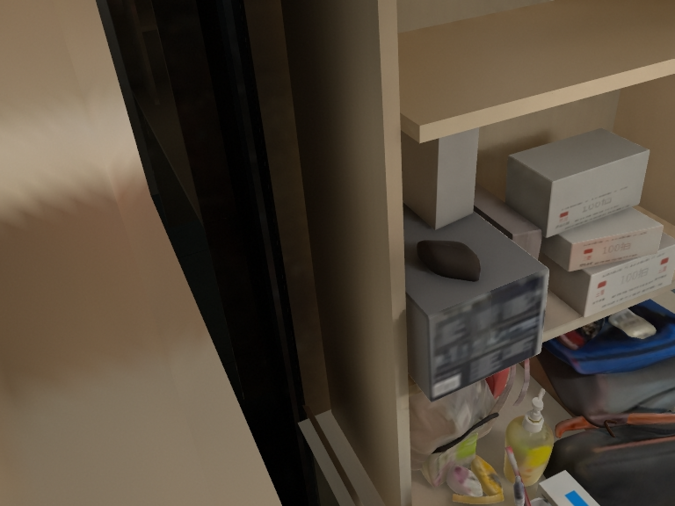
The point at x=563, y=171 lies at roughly 80.6 cm from the camera.
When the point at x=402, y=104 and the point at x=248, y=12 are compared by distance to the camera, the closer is the point at x=402, y=104.
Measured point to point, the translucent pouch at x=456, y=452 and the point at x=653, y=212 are 53.6 cm apart.
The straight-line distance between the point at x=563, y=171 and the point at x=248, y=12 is 44.4 cm.
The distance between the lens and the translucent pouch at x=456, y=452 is 100.2 cm.
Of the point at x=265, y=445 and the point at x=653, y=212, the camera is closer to the point at x=653, y=212.
